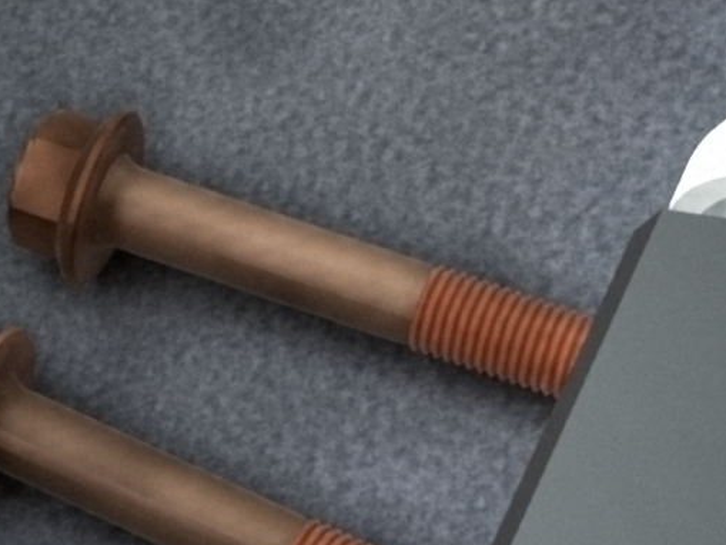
How far apart, point to point, are the point at (90, 227) and the point at (130, 32), in meters? Roughly is fine. Leave out the unit.
Answer:
0.04
Which is at less depth: the point at (696, 337) or the point at (141, 482)?
Answer:
point at (696, 337)
Is the point at (119, 44) less than 1.1 m away from where the picture was taken? Write 1 for yes and 0 for no.
Answer:
1
Need depth of the point at (130, 32) from the camera. Answer in meters. Roughly is fine. Leave out the unit.
Answer:
0.59
